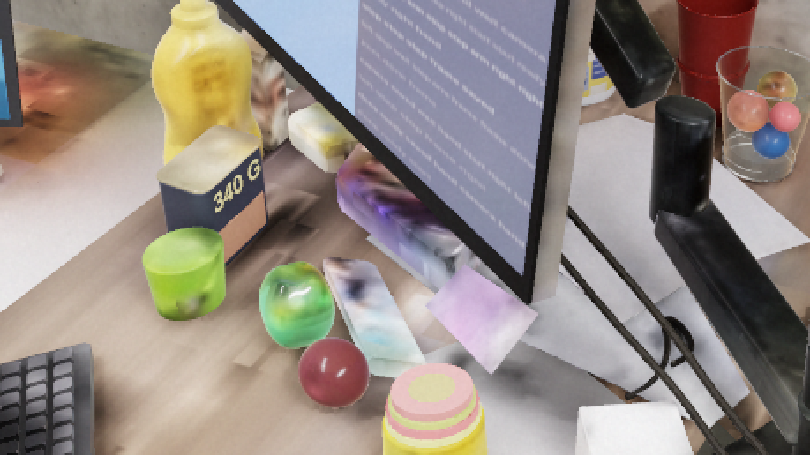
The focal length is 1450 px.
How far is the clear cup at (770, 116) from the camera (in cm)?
138.6
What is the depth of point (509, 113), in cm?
97.9
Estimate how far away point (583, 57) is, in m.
0.924
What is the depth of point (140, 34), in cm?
183.8
